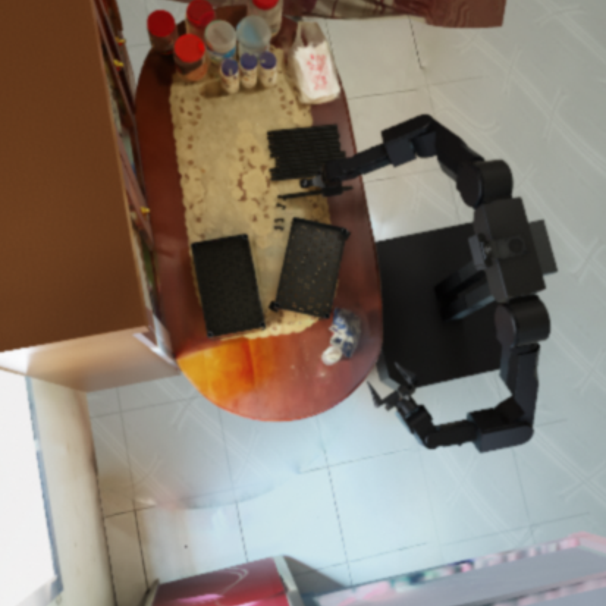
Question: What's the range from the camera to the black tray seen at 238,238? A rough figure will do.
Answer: 2.7 m.

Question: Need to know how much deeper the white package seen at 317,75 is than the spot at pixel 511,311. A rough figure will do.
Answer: 0.7 m.

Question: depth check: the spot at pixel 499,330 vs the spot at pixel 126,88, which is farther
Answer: The spot at pixel 126,88.

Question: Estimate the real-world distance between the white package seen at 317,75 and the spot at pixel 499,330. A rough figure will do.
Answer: 1.2 m.

